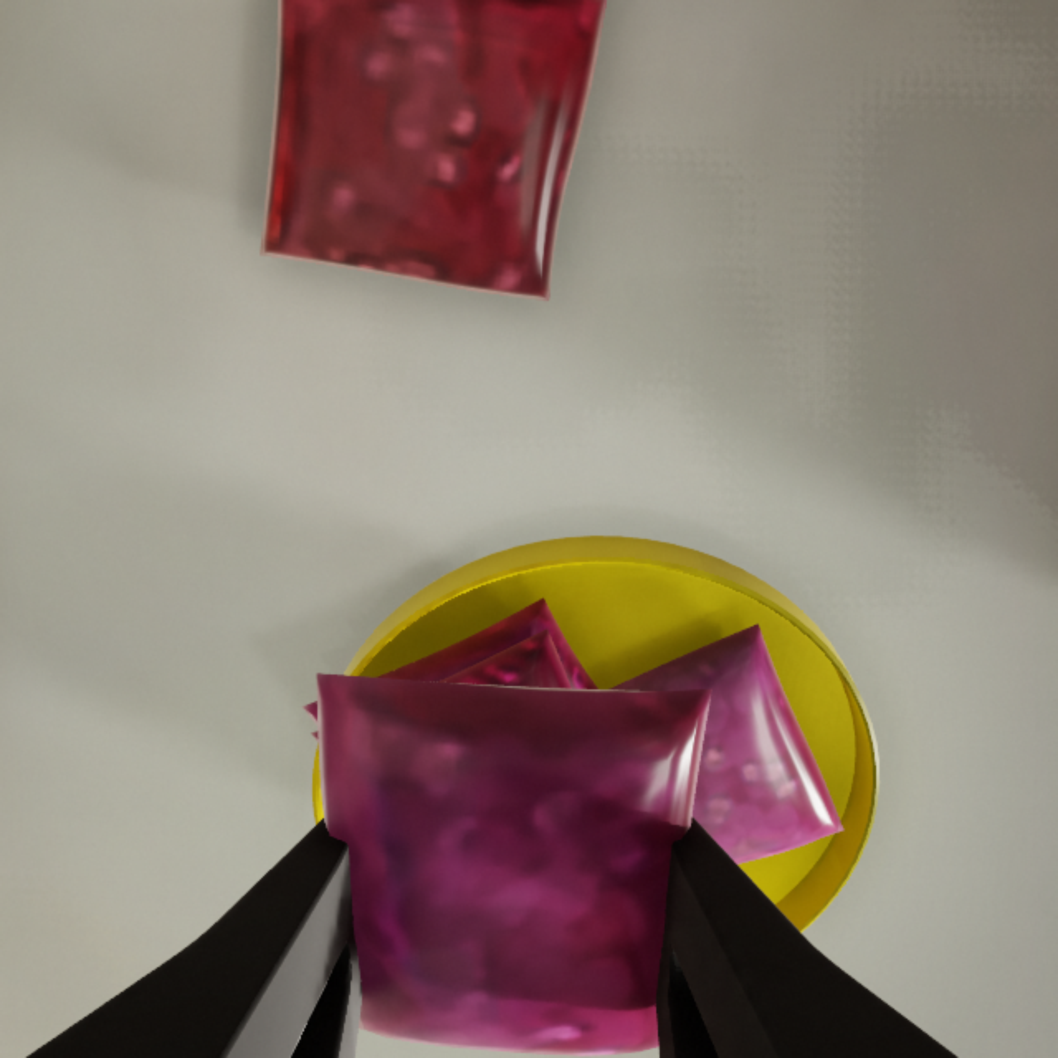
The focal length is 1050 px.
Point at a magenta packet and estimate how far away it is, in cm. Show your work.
Location: (447, 872)
Opposite edges: (349, 860), (669, 873)
Apparent size = √((669 - 349)² + (873 - 860)²) = 320 px
True size ≈ 3.1 cm
Depth = focal length × true size / apparent size = 1050 × 3.1 / 320 = 10.2 cm
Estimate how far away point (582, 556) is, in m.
0.188
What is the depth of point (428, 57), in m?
0.150
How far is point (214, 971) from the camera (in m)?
0.074
